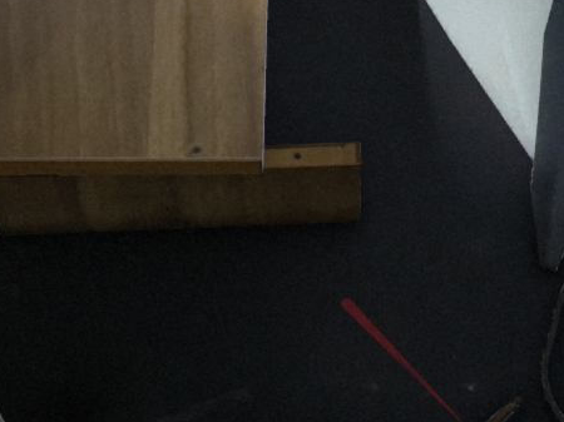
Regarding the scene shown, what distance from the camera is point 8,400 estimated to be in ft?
3.274

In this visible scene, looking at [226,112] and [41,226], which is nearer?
[226,112]

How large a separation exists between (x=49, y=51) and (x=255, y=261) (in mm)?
158

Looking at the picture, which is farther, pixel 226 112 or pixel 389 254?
pixel 389 254

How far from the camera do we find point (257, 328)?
3.319ft

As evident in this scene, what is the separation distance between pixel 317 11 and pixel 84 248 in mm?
189

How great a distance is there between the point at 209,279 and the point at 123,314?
4.8 centimetres

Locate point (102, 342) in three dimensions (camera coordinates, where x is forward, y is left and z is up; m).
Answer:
(1.010, 0.092, -0.067)

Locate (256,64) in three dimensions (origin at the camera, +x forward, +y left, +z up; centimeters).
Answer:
(95.3, 1.2, 7.1)

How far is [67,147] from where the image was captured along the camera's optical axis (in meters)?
0.928

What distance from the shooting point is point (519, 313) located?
3.319 feet

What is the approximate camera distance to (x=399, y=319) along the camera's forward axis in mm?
1012

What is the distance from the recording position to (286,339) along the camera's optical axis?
1.008 metres

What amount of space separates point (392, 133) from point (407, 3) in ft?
0.272

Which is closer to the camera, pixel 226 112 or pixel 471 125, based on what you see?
pixel 226 112

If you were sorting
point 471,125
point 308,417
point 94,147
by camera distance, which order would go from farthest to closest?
point 471,125
point 308,417
point 94,147

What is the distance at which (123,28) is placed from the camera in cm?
96.8

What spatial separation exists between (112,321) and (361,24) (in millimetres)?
220

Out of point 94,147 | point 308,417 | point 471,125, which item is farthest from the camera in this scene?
point 471,125

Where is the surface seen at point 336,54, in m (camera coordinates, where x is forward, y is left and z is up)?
(1.083, -0.030, 0.086)

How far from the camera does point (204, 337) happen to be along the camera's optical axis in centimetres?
101.0

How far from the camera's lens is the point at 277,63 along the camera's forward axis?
108.1 centimetres

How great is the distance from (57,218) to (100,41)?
10.8cm
